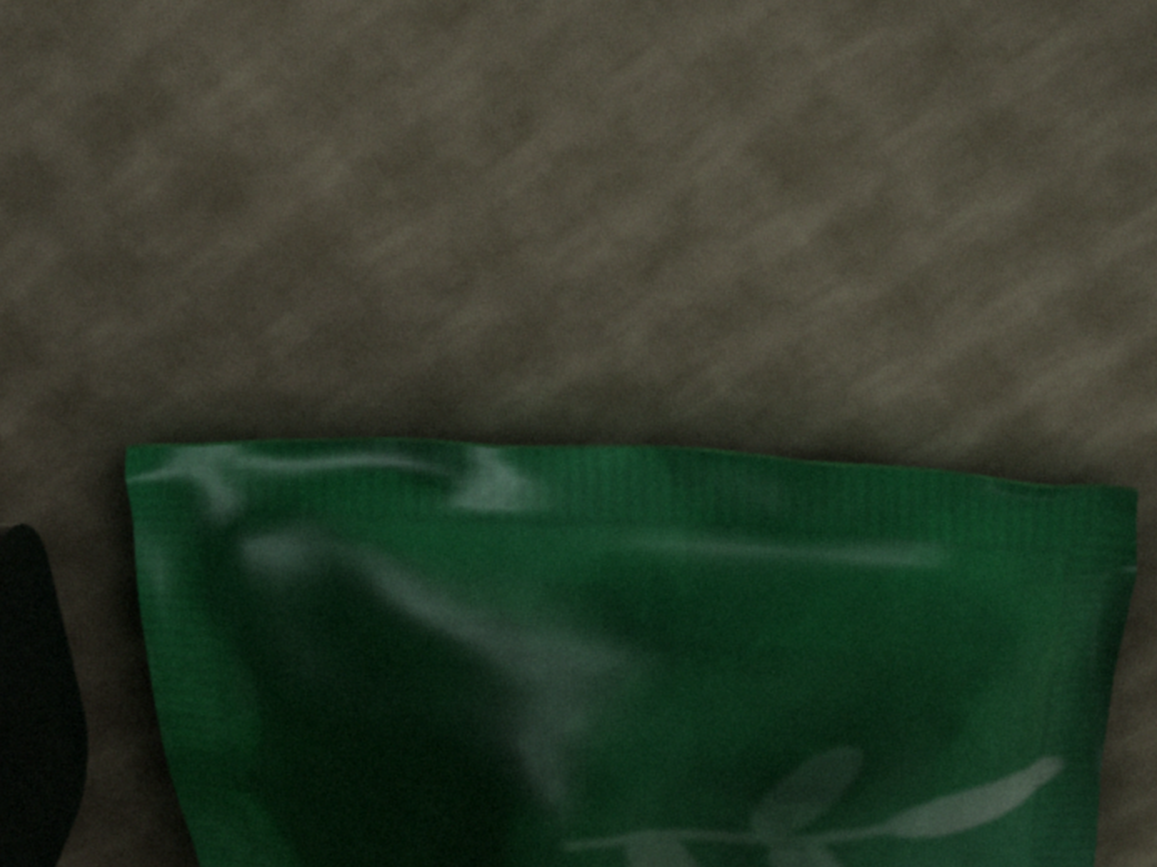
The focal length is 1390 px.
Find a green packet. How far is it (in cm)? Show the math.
Pixel: (417, 781)
Edges: (173, 786), (1100, 786)
Size in pixels = 1100 - 173 = 927 px
Real size ≈ 8.5 cm
Distance = focal length × real size / size in pixels = 1390 × 8.5 / 927 = 12.7 cm
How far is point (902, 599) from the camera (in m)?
0.112
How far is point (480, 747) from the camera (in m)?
0.119
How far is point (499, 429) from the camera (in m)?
0.113
